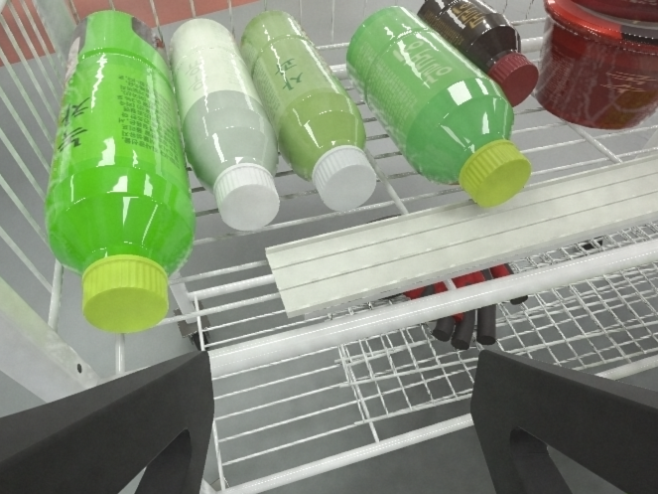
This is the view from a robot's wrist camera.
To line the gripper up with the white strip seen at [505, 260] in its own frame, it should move 9.8 cm right and 2.1 cm down.
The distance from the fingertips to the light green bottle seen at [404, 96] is 20.4 cm.
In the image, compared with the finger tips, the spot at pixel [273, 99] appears higher.
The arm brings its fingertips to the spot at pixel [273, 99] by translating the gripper 2.9 cm left, 6.1 cm up and 19.9 cm forward.
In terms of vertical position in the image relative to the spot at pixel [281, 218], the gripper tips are further down.
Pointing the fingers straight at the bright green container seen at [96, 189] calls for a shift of 9.0 cm left and 2.2 cm up.
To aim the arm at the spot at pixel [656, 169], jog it 21.3 cm right and 2.1 cm up.
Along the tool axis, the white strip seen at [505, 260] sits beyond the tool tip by 13.8 cm.
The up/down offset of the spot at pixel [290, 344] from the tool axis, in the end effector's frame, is 4.8 cm down.
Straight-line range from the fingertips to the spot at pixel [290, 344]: 10.9 cm.
